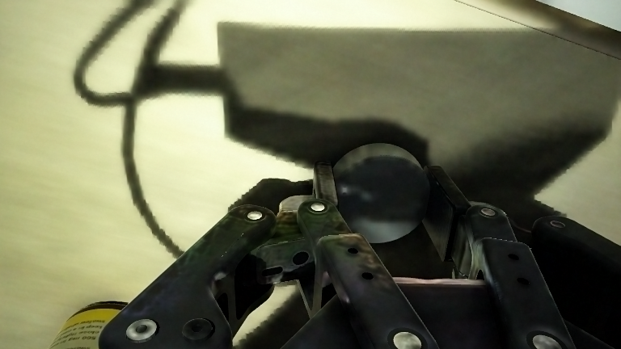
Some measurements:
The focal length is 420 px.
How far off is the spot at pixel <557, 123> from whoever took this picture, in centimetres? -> 16.9cm
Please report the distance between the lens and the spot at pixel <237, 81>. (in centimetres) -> 15.7cm
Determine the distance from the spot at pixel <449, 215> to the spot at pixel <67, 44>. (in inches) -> 5.7in
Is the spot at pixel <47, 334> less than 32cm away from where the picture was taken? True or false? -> true
